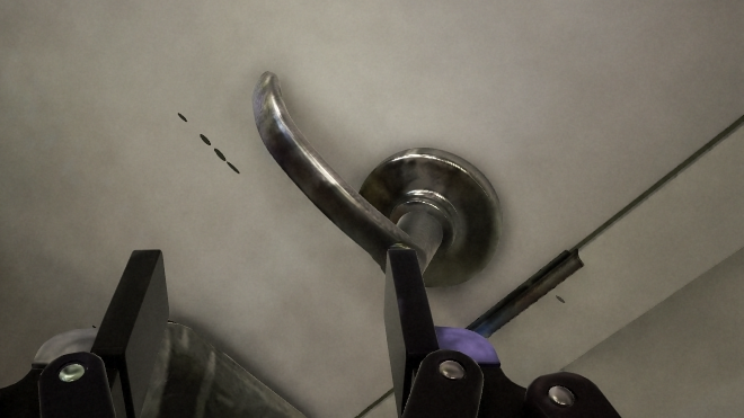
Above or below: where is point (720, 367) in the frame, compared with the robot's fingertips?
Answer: Below.
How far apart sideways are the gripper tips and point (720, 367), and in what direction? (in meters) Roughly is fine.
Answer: 0.25 meters to the right.
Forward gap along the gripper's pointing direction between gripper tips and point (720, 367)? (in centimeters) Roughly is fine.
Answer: Approximately 15 centimeters.
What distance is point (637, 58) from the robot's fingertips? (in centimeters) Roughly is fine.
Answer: Approximately 26 centimeters.
